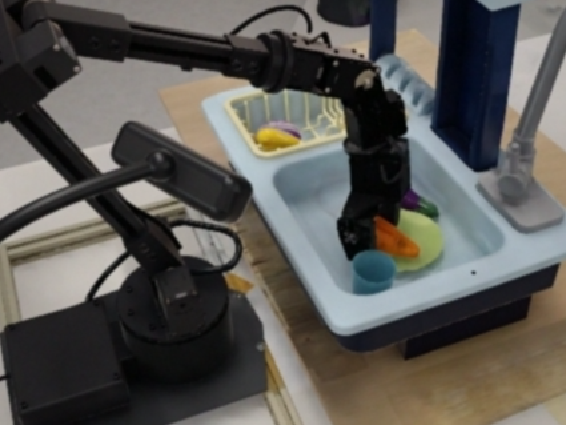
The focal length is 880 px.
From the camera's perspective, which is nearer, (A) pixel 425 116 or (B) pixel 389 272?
(B) pixel 389 272

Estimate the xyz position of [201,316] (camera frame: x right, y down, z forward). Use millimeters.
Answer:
(-68, 87, 746)

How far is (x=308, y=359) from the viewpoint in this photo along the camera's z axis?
33.01 inches

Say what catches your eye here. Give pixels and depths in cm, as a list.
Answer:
- toy sink (466, 112): 83.7 cm
- yellow dish rack (263, 155): 83.8 cm

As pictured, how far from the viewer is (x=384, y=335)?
0.741 meters

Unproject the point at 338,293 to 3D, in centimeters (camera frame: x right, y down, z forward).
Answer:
(4.5, 6.5, 71.1)

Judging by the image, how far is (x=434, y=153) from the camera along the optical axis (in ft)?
2.747

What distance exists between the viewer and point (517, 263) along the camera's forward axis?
2.388 ft

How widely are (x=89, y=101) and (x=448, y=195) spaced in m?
1.764

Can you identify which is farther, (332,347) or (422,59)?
(422,59)

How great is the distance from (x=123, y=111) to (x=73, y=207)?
1408 millimetres

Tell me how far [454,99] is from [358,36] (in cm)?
181.6

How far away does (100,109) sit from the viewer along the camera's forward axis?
7.873ft

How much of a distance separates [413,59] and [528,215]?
1.582ft

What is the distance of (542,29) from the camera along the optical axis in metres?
2.593

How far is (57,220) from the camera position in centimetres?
100.7

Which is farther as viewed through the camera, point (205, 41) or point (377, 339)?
point (377, 339)

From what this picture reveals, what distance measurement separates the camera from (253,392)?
31.47 inches
